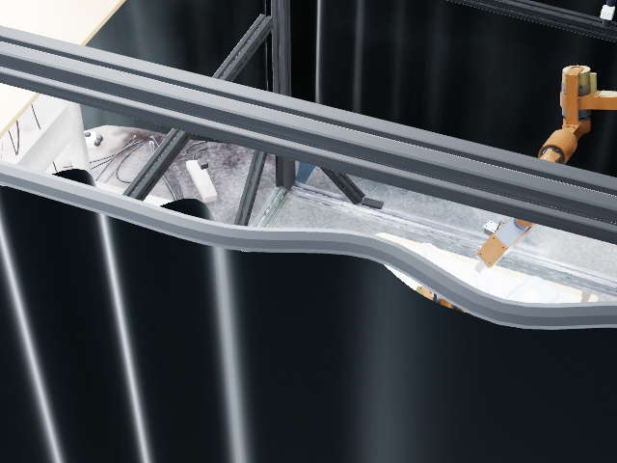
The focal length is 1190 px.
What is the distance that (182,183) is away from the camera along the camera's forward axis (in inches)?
163.00

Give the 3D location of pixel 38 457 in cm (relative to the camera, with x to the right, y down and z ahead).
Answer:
(-32.2, 26.9, 141.4)

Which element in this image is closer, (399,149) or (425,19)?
(399,149)

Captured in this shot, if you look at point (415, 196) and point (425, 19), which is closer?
point (425, 19)

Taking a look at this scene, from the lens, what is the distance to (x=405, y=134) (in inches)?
45.56

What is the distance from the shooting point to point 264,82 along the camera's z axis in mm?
3959

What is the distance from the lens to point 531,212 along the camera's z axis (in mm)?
1123

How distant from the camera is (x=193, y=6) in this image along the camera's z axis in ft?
12.33

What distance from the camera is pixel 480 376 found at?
96.1cm

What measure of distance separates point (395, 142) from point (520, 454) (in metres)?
0.32

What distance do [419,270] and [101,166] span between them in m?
3.39

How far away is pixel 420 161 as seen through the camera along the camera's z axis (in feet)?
3.72

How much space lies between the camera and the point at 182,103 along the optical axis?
1202mm

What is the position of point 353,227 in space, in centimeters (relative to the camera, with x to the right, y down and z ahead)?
(15.0, -1.5, 398.5)

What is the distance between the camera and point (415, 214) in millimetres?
4028

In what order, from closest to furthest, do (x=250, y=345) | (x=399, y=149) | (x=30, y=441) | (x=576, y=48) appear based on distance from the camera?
(x=250, y=345), (x=399, y=149), (x=30, y=441), (x=576, y=48)

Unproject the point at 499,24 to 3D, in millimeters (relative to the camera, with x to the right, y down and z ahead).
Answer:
(586, -633, 3633)

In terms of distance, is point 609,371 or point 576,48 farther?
point 576,48

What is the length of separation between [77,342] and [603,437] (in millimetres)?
515

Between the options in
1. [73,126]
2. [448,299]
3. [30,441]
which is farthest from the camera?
[73,126]

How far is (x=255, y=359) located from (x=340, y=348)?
78mm

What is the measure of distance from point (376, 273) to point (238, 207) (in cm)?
294.8

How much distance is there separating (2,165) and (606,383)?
0.54 metres
